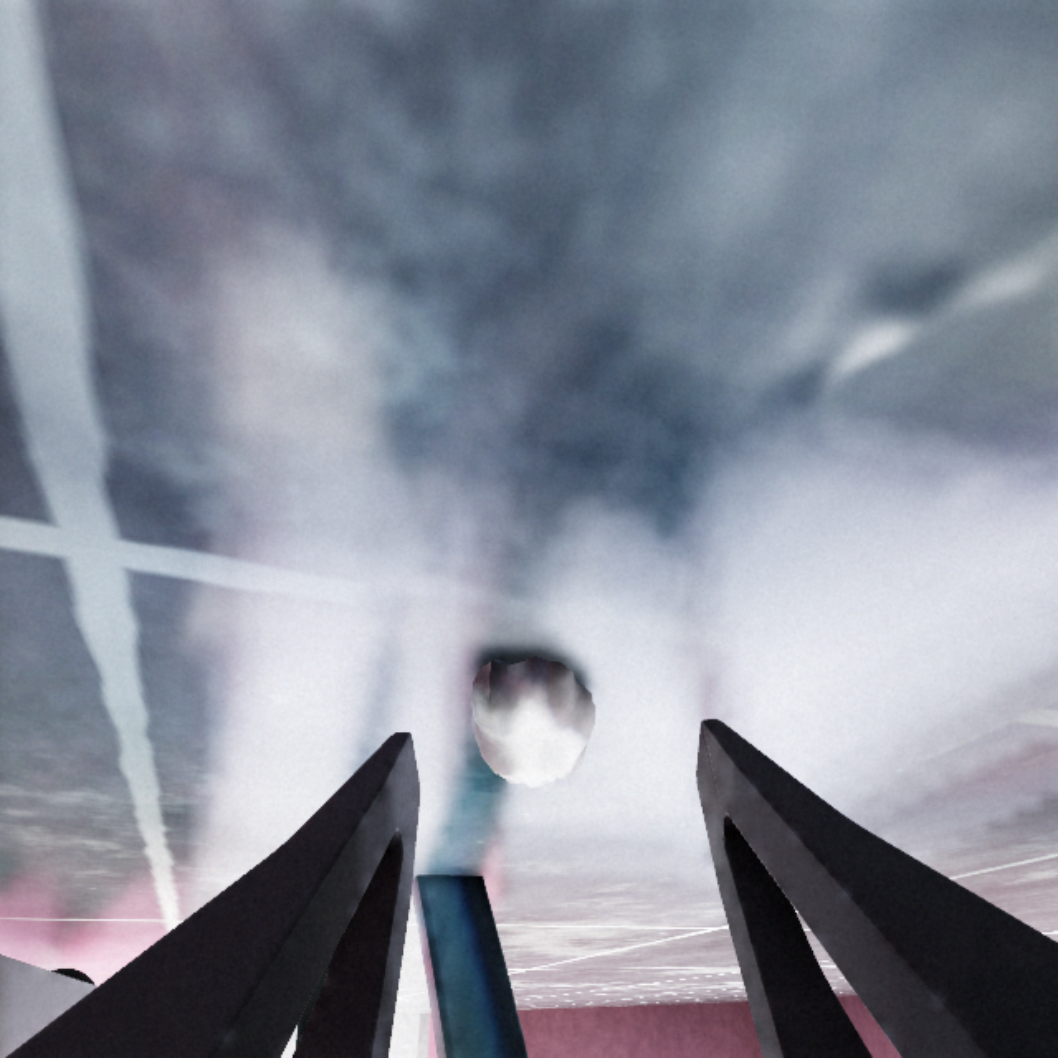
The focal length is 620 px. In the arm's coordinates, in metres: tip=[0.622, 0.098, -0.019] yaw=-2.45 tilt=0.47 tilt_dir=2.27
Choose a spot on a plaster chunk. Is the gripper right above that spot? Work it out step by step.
Plaster chunk: at (538, 710)
Where the gripper would land: (550, 642)
Offset right in the picture ≈ -0.003 m
Offset up in the picture ≈ -0.011 m
Picture right, in the arm's axes = (cos(yaw), sin(yaw)) = (cos(-2.45), sin(-2.45)) = (-0.770, -0.638)
Picture up, in the arm's axes = (-sin(yaw), cos(yaw)) = (0.638, -0.770)
Move = offset right * picture right + offset up * picture up = -0.003 * (-0.770, -0.638) + (-0.011) * (0.638, -0.770) = (-0.005, 0.010) m
New position = tip + move = (0.622, 0.098) + (-0.005, 0.010) = (0.617, 0.108) m
Length of the move = sqrt((-0.005)^2 + 0.010^2) = 0.011 m
Lined up (within 0.02 m)? 0.011 < 0.02, so yes
